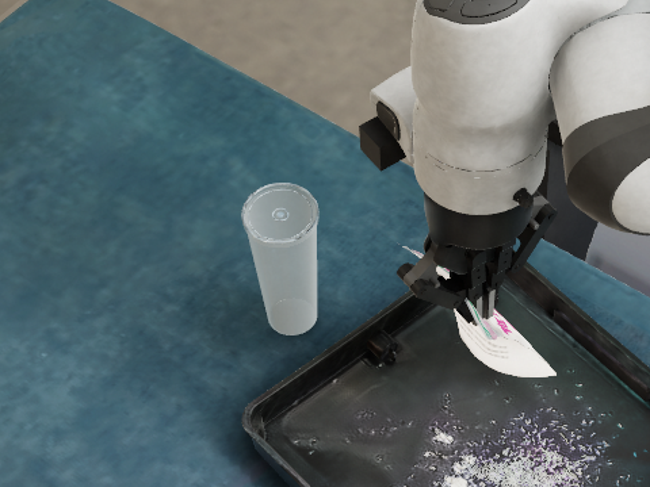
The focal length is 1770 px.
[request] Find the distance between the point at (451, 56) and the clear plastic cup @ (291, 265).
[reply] About 0.37 m
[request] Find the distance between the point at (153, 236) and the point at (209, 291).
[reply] About 0.08 m
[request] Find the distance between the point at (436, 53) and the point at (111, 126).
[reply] About 0.63 m
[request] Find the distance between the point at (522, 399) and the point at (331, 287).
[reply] About 0.20 m
